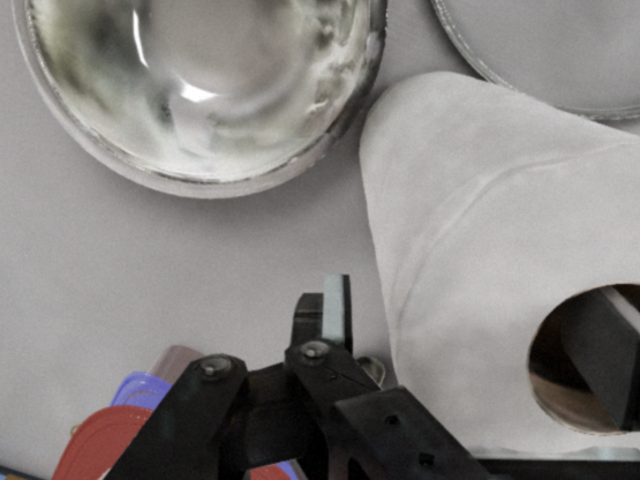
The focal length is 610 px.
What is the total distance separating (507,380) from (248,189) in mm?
225

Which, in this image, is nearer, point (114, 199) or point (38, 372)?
point (114, 199)

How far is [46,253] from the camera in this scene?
448mm

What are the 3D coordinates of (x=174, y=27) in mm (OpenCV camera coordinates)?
(-94, -137, 392)

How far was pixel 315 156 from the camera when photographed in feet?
1.12

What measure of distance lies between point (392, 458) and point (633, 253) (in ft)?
0.29

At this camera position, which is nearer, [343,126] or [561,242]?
[561,242]

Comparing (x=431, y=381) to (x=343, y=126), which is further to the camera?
(x=343, y=126)

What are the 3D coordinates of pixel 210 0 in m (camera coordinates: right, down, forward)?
(-0.070, -0.152, 0.386)

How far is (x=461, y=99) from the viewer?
0.25m

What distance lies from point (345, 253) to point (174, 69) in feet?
0.56

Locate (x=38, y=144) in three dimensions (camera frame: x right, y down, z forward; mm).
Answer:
(-195, -66, 422)

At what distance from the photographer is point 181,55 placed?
1.306 feet

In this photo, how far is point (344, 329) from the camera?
12.9cm

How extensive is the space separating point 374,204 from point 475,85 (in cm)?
8.6

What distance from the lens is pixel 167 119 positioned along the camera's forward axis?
0.39 m

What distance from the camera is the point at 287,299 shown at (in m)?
0.45

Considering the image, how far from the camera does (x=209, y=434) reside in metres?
0.10

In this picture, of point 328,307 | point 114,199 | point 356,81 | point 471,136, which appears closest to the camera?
point 328,307

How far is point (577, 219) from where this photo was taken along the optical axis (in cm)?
13.8

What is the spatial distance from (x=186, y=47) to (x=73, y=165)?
116 millimetres

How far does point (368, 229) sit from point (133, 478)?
356 mm

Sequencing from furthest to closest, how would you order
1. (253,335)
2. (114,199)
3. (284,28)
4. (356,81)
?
1. (253,335)
2. (114,199)
3. (284,28)
4. (356,81)
